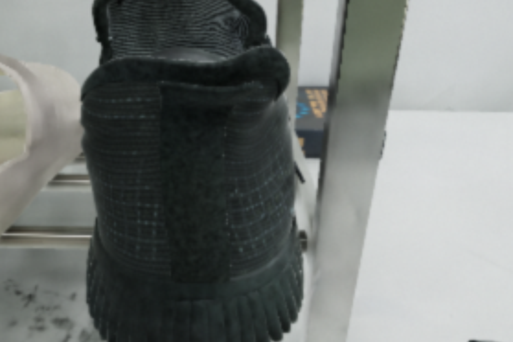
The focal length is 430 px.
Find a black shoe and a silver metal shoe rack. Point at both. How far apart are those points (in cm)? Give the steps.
Black shoe: pixel (212, 225), depth ≈ 13.1 cm
Silver metal shoe rack: pixel (374, 15), depth ≈ 13.5 cm
Offset in the image plane ≈ 8.2 cm
Depth offset = 13.5 − 13.1 = 0.4 cm
Total distance = √(offset in the image plane² + depth offset²) = √(8.2² + 0.4²) = 8.2 cm
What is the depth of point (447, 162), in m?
0.463
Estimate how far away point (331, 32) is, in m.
0.573
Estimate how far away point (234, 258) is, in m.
0.139
